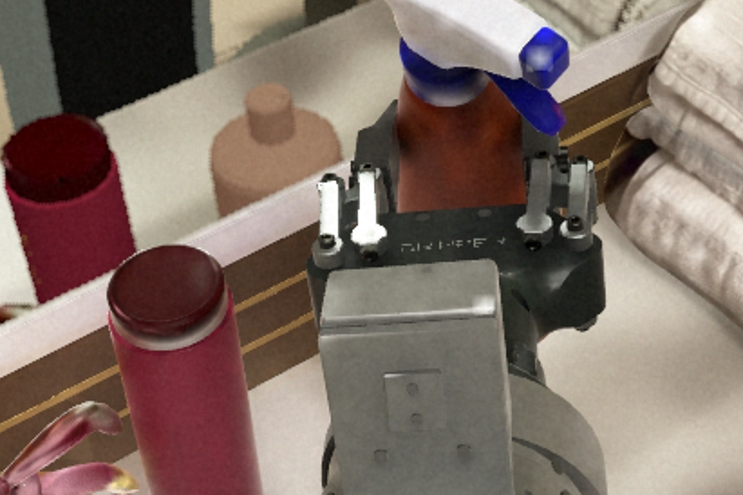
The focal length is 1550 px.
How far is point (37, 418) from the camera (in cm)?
85.4
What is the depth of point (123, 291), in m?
0.759
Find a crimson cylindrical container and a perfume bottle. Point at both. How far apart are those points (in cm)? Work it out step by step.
Crimson cylindrical container: pixel (194, 456), depth ~ 80.1 cm
Perfume bottle: pixel (31, 459), depth ~ 77.9 cm
Gap across the image ~ 7.8 cm
Depth gap = 80.1 - 77.9 = 2.2 cm
Total distance = sqrt(gap across the image**2 + depth gap**2) = sqrt(7.8**2 + 2.2**2) = 8.1 cm
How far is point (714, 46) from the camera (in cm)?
95.8
